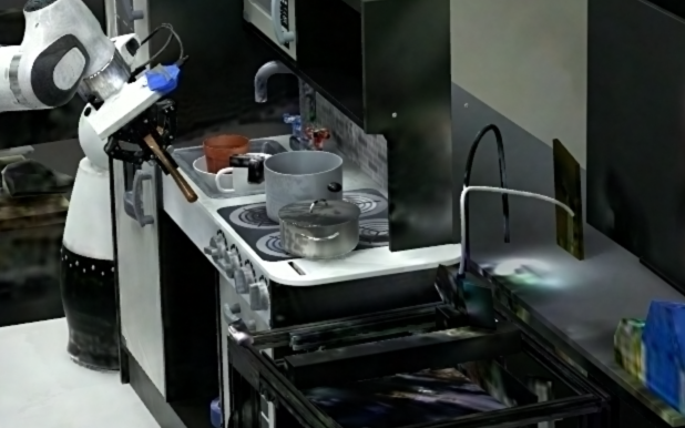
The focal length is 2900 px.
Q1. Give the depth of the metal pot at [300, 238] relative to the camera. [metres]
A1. Estimated at 4.17 metres.

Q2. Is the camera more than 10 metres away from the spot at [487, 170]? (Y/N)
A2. N

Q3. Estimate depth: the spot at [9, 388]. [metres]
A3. Depth: 5.10 metres.

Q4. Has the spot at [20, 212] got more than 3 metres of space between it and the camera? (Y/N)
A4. Y

